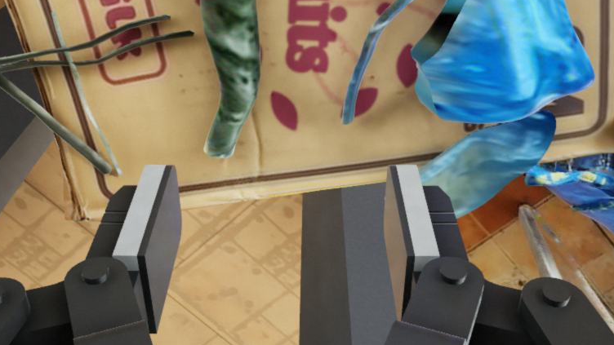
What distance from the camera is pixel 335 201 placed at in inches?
44.00

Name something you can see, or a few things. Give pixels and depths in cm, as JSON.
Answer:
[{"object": "crumpled blue plastic bag", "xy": [487, 66], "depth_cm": 28.8}]

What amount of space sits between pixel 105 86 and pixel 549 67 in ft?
0.625

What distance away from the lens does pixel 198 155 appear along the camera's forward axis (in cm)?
35.1

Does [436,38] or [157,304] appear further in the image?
[436,38]

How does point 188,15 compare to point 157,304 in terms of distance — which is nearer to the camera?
point 157,304

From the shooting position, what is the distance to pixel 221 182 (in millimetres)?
357

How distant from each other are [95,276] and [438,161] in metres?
0.223

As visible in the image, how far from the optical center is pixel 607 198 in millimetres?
1260

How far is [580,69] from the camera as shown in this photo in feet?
0.935

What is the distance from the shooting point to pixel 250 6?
0.307 metres

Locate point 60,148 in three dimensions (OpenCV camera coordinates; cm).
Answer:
(-11.7, -1.2, 35.2)

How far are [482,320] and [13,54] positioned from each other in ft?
3.227

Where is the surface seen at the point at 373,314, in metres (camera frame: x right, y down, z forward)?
(0.078, 0.167, 0.875)

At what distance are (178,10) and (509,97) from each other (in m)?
0.144

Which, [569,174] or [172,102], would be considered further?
[569,174]

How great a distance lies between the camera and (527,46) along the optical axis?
284mm

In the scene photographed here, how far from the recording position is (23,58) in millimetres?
321
